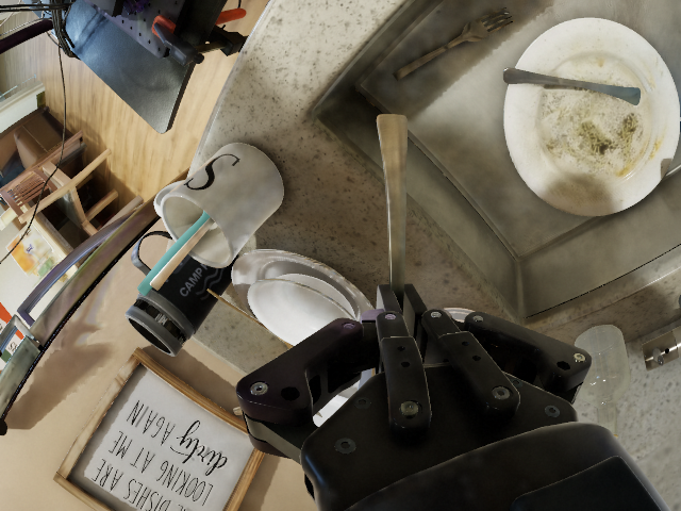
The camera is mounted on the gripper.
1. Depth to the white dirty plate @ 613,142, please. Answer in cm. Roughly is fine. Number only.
26
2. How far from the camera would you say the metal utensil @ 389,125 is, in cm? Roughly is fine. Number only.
15
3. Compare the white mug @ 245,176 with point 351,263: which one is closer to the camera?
white mug @ 245,176
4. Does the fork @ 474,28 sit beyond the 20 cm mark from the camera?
Yes.
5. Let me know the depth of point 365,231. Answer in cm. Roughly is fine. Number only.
33
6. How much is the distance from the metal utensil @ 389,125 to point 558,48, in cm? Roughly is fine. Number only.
28
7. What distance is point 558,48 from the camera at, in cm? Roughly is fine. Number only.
22
